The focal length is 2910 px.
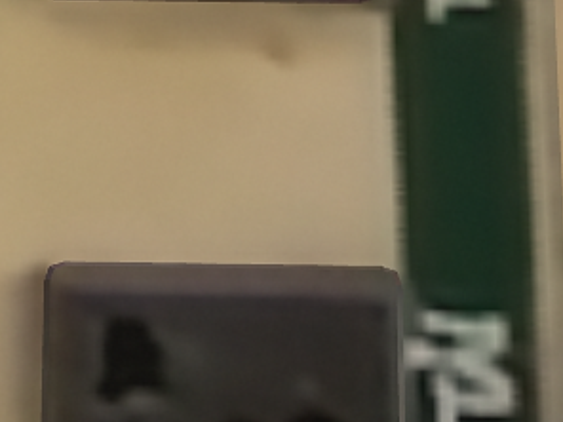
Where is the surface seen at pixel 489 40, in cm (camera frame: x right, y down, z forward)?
(2.6, -2.1, 36.9)

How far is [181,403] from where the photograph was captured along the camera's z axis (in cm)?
34.9

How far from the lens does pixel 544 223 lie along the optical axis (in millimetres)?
361

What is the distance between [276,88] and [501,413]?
0.163 ft

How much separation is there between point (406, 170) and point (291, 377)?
0.03m

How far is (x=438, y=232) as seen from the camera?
36.0cm

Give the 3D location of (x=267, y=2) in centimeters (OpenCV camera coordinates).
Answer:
(-0.2, -2.6, 36.9)

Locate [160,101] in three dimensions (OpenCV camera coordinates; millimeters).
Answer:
(-15, -14, 364)

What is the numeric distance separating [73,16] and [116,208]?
2.6cm

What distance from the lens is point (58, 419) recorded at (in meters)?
0.35

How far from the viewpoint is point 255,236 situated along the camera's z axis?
0.36 m

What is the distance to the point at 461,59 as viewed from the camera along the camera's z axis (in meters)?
0.37

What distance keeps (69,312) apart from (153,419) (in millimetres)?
17

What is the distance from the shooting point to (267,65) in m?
0.37

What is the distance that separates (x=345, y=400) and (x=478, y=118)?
0.04 metres

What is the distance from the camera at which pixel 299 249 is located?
0.36 meters

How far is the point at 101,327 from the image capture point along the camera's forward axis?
352mm
